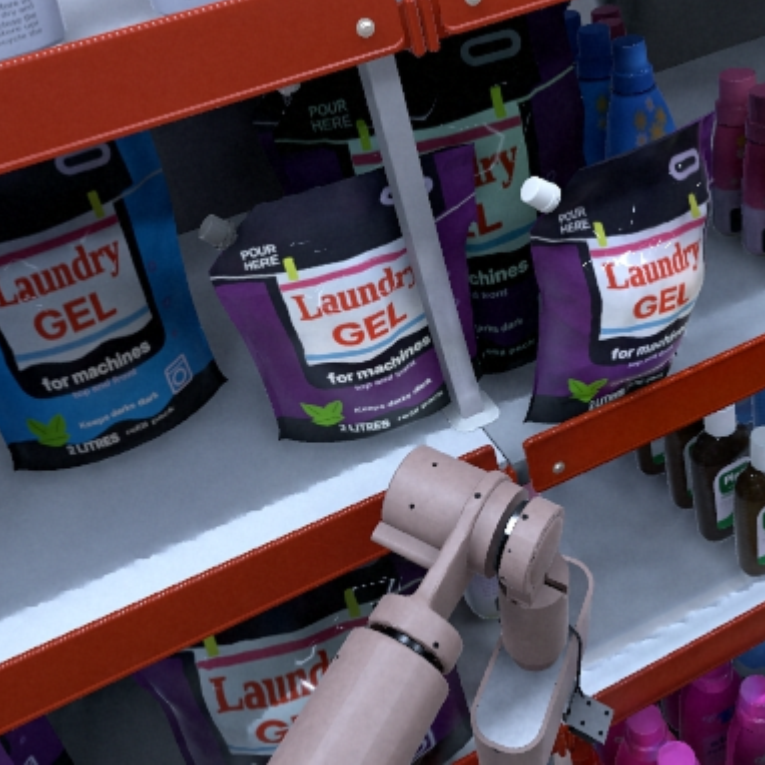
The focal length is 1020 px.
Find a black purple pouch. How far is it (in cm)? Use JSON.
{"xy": [645, 217], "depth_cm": 72.0}
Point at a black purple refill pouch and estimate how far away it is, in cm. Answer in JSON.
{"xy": [283, 267], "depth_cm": 74.2}
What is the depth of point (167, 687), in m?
0.81
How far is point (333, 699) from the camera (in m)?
0.55
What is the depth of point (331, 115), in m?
0.78
